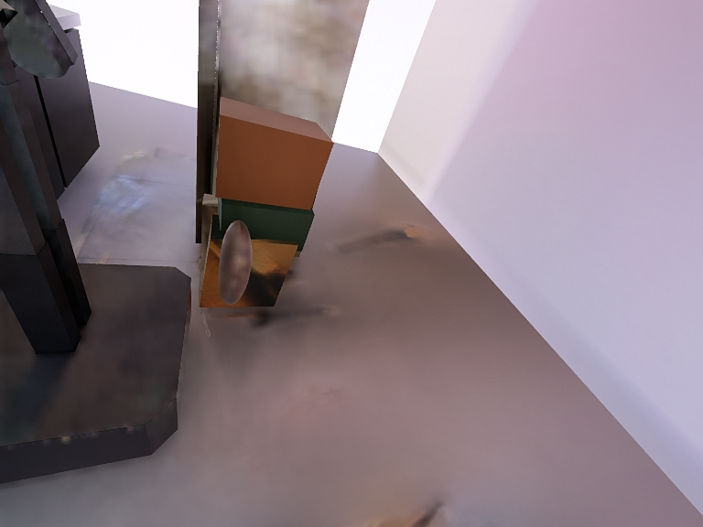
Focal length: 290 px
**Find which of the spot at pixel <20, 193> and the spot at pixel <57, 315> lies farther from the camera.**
The spot at pixel <57, 315>.

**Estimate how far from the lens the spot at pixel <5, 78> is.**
0.505 meters.

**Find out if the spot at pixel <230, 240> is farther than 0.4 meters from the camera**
Yes.

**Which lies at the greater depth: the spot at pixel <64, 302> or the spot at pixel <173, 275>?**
The spot at pixel <173, 275>.

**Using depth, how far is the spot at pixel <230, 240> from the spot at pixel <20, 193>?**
0.428 meters.

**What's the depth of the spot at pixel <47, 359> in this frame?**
0.786 meters.

